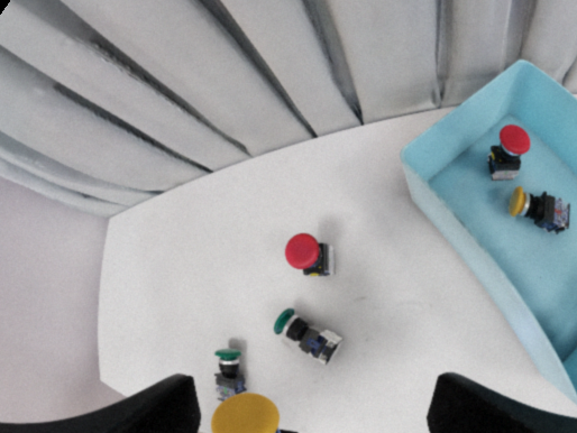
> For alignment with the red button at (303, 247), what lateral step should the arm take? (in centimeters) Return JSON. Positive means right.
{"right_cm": -1.1}
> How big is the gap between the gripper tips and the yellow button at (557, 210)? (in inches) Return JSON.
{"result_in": 12.7}
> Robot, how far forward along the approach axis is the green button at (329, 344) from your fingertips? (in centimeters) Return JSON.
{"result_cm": 19.7}
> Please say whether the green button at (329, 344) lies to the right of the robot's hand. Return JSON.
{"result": true}
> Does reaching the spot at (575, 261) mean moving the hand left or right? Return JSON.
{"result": "right"}
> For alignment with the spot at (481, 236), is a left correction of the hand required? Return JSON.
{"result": false}
